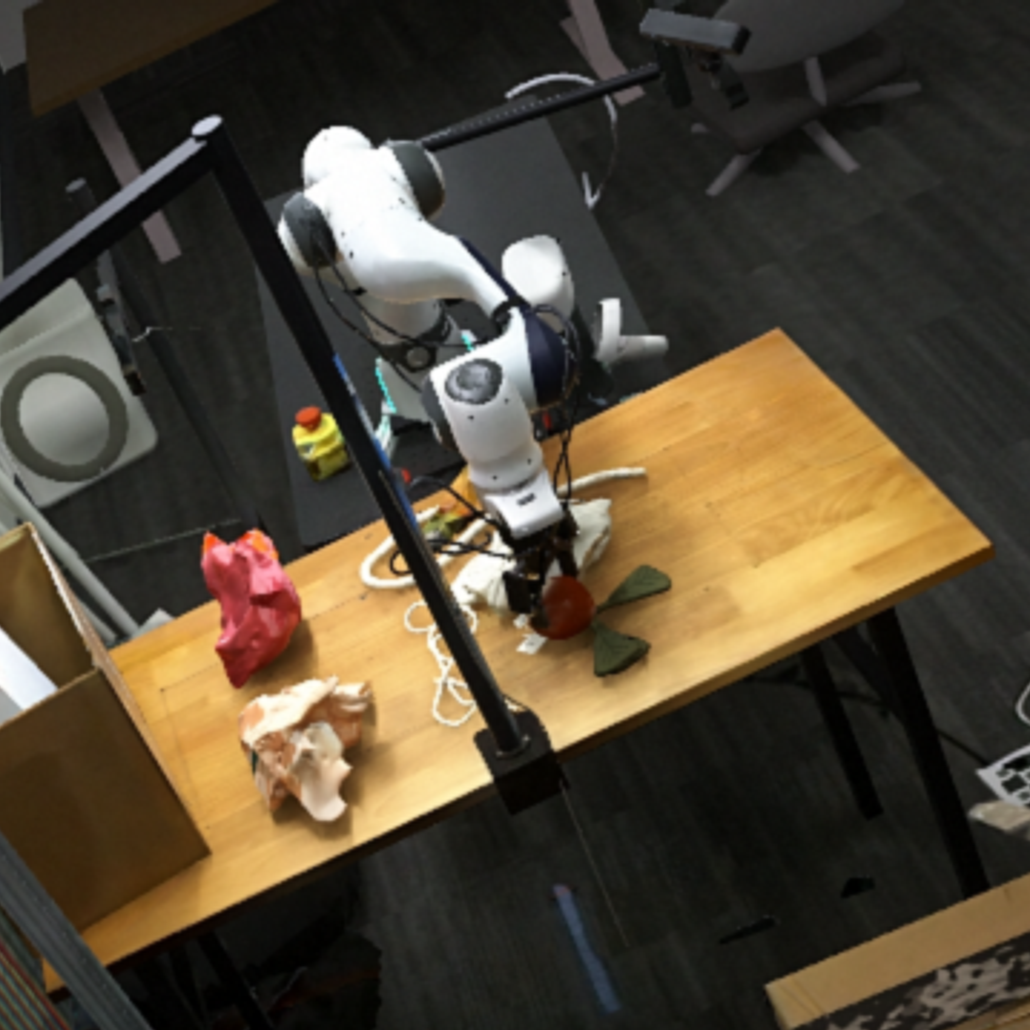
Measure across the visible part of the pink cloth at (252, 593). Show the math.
Actual size ≈ 17.1 cm
Edges: (243, 536), (264, 665)
Size in pixels = √((264 - 243)² + (665 - 536)²) = 131 px
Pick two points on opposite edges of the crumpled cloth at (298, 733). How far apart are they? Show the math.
Actual size ≈ 15.1 cm
Edges: (282, 800), (312, 680)
Size in pixels = √((312 - 282)² + (800 - 680)²) = 124 px
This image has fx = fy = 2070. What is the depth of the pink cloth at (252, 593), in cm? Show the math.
Depth = focal length · actual size / size in pixels = 2070 · 17.1 / 131 = 270.2 cm
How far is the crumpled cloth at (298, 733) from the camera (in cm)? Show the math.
Depth = focal length · actual size / size in pixels = 2070 · 15.1 / 124 = 252.1 cm
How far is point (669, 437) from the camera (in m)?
2.765
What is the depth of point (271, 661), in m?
2.747
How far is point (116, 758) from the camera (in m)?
2.401
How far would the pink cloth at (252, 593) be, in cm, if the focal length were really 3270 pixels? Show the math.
Depth = focal length · actual size / size in pixels = 3270 · 17.1 / 131 = 426.8 cm
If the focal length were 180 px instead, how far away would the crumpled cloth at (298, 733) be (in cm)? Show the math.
Depth = focal length · actual size / size in pixels = 180 · 15.1 / 124 = 21.9 cm
